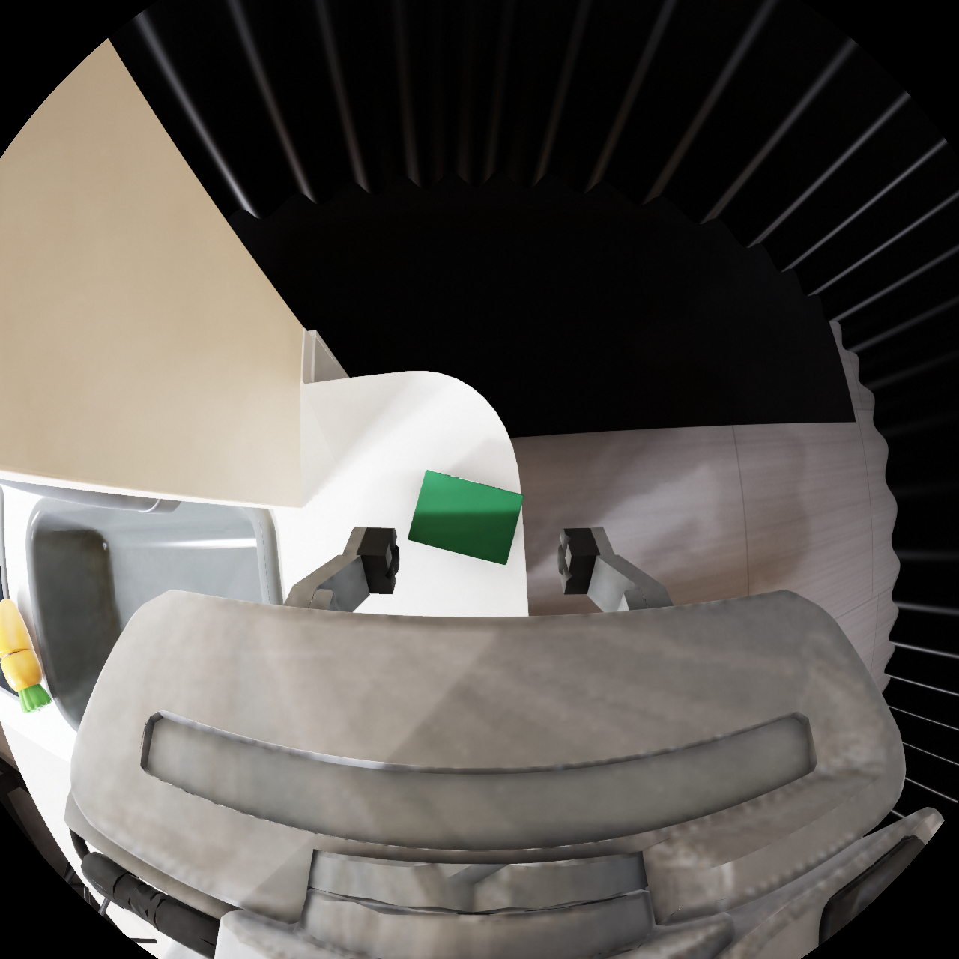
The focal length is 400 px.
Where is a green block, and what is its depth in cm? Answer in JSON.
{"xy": [468, 527], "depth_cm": 14.0}
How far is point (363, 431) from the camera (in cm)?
18.0
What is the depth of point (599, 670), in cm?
7.4
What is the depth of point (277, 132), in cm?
55.7
